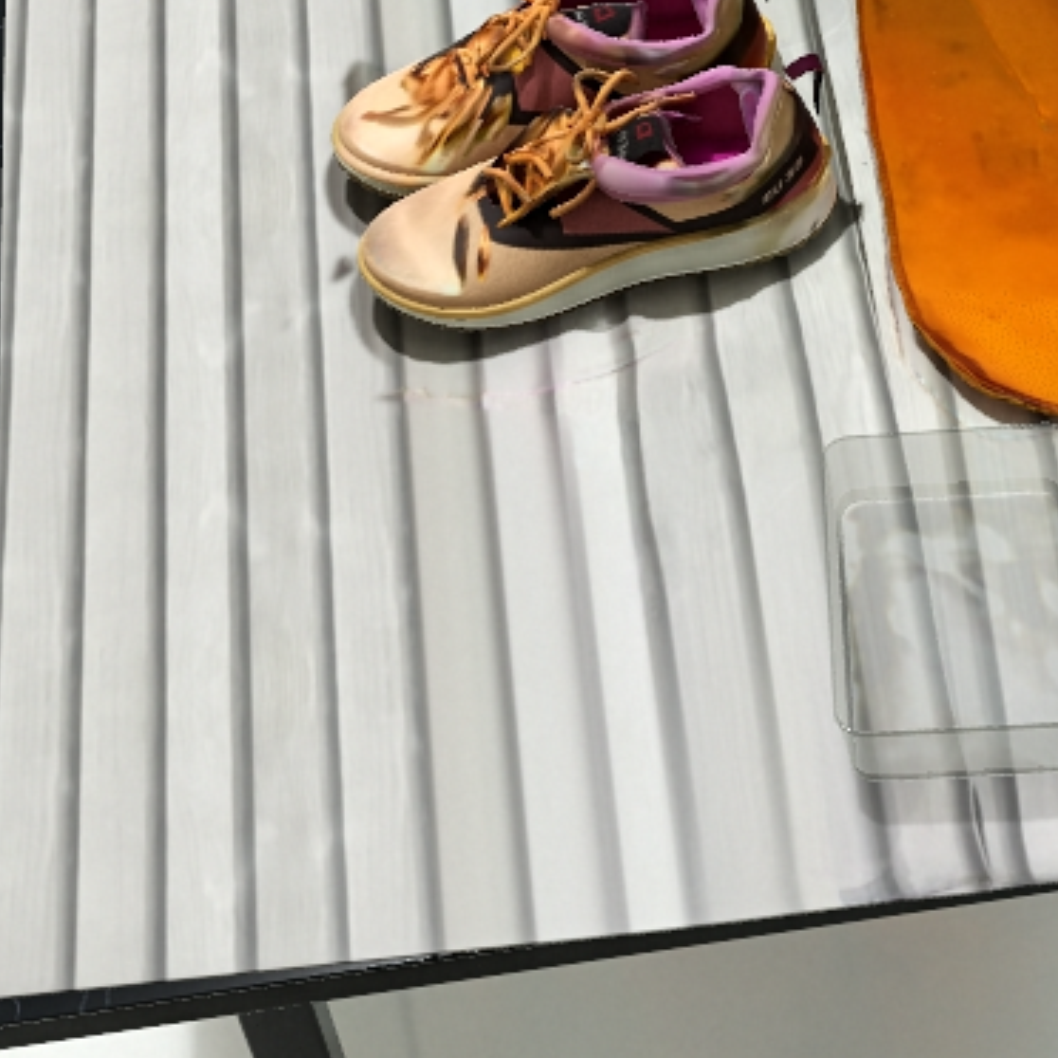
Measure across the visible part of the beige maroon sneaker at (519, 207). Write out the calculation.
Real size ≈ 24.4 cm
Endpoints: (358, 251), (815, 127)
Size in pixels = √((815 - 358)² + (251 - 127)²) = 474 px
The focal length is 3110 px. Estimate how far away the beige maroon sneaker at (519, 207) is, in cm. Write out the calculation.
Depth = focal length × real size / size in pixels = 3110 × 24.4 / 474 = 160.1 cm
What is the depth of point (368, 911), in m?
1.412
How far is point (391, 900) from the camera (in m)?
1.414
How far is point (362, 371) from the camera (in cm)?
162.6
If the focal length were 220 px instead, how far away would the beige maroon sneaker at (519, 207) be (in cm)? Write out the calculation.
Depth = focal length × real size / size in pixels = 220 × 24.4 / 474 = 11.3 cm
